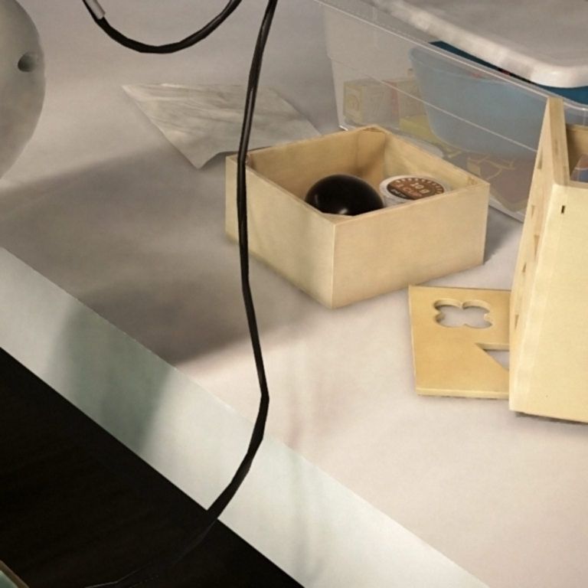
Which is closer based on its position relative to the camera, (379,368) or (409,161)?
(379,368)

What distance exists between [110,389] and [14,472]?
1743 mm

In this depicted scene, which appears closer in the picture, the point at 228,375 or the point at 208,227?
the point at 228,375

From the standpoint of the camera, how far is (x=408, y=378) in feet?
2.893

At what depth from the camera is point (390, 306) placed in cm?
96.4

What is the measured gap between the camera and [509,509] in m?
0.764

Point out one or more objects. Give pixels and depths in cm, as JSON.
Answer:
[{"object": "whitish wrinkled sheet", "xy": [187, 106], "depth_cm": 127.6}, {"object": "wooden sorter lid", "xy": [439, 351], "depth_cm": 89.9}]

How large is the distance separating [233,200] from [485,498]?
0.342 m

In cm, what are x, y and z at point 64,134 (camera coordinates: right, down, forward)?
(-19.2, -13.4, 122.6)

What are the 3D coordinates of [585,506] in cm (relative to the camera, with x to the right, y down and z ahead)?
(15.3, 11.2, 76.9)

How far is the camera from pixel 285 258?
98.9 centimetres

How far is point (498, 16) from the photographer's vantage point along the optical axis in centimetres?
114.9

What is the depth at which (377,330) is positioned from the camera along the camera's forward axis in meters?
0.935

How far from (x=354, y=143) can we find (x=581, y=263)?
330 millimetres

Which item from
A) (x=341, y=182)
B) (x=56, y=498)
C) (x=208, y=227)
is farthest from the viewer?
(x=56, y=498)

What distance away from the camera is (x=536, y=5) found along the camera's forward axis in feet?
3.903

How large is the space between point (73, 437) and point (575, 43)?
5.961 ft

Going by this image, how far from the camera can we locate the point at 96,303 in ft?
3.139
